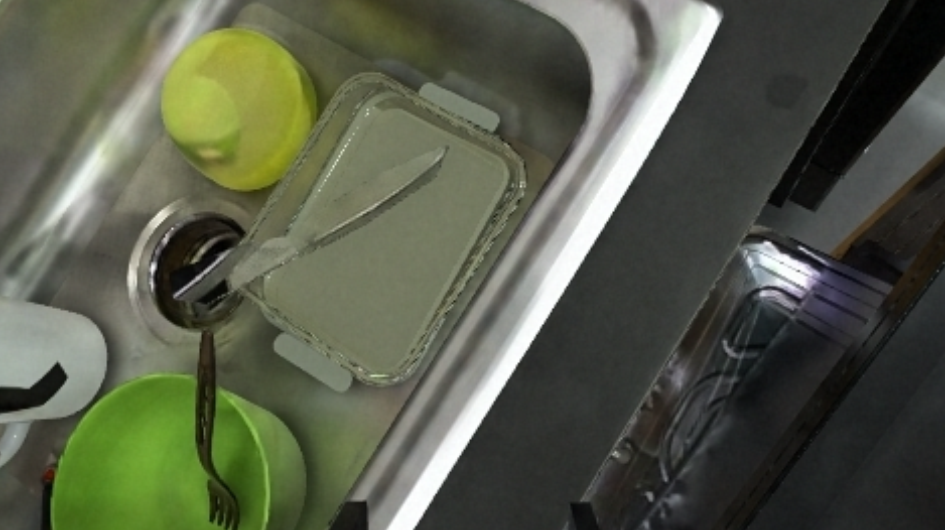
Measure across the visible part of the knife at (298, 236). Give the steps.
True size ≈ 19.6 cm
Edges: (173, 296), (438, 169)
Size in pixels = sqrt((438 - 173)^2 + (296 - 169)^2) = 294 px
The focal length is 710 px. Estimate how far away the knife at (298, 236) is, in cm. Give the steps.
Depth = focal length * true size / size in pixels = 710 * 19.6 / 294 = 47.3 cm
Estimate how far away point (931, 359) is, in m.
0.322
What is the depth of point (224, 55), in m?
0.479
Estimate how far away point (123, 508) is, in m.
0.457
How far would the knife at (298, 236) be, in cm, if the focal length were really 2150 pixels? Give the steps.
Depth = focal length * true size / size in pixels = 2150 * 19.6 / 294 = 143.3 cm
